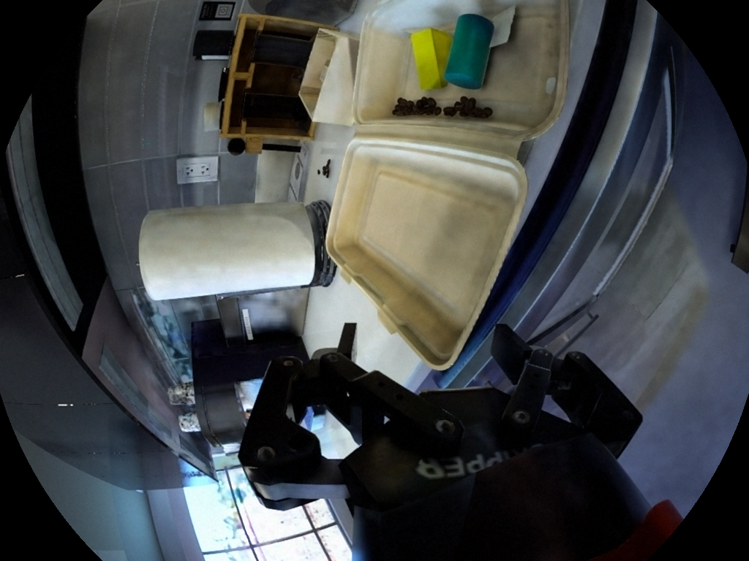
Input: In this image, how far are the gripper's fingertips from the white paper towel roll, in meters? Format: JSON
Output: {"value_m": 0.31}
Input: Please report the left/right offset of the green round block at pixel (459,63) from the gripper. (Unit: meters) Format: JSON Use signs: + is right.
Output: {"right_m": 0.03}
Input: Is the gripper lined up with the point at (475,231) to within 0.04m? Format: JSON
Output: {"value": false}
